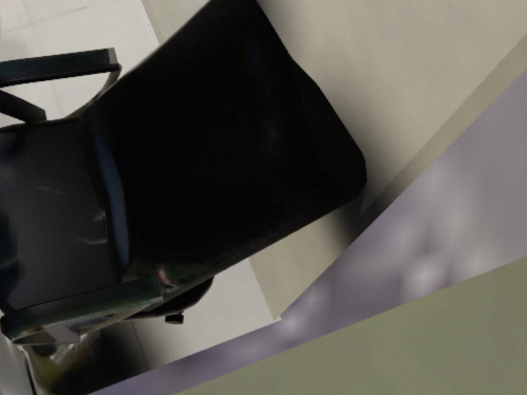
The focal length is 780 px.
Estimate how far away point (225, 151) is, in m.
1.48
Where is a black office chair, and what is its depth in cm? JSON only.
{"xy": [200, 162], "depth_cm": 155.1}
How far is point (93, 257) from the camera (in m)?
1.82
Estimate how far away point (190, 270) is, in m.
1.57
